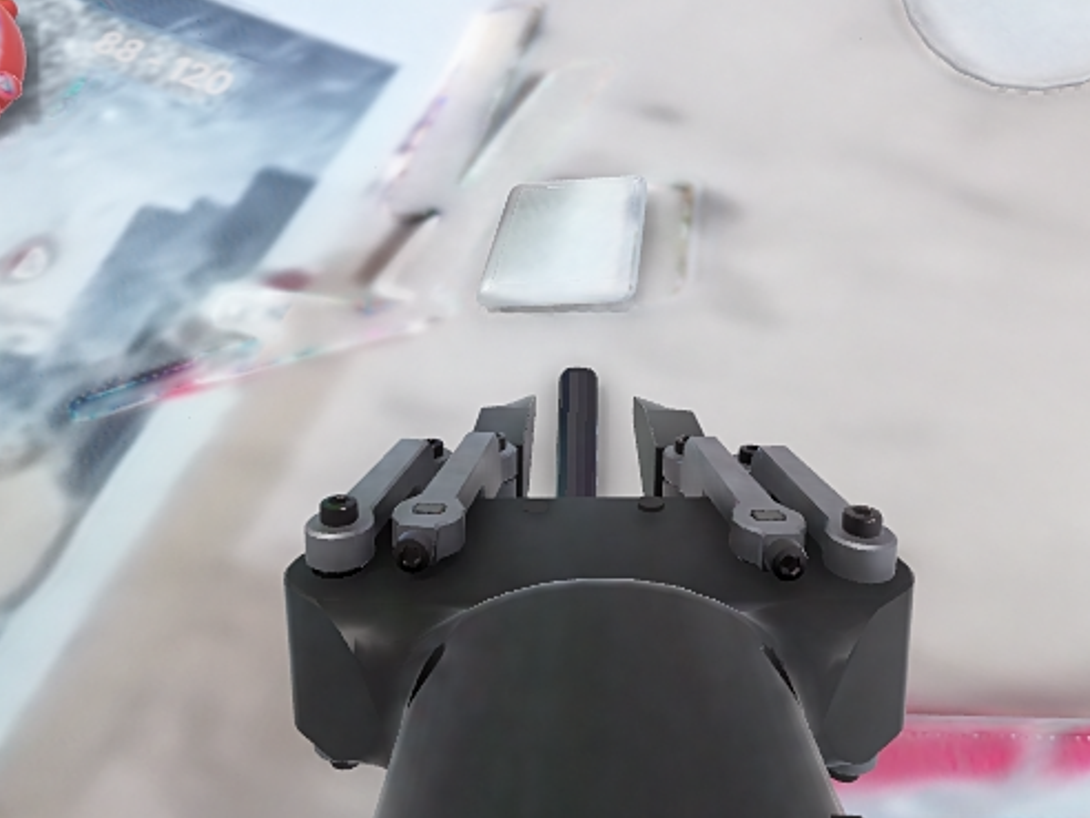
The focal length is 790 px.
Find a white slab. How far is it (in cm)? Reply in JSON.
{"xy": [528, 260], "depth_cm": 32.6}
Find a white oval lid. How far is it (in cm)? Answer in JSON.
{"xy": [973, 12], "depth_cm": 40.6}
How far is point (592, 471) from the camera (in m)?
0.285
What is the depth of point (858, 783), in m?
0.242
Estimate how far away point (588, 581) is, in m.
0.090
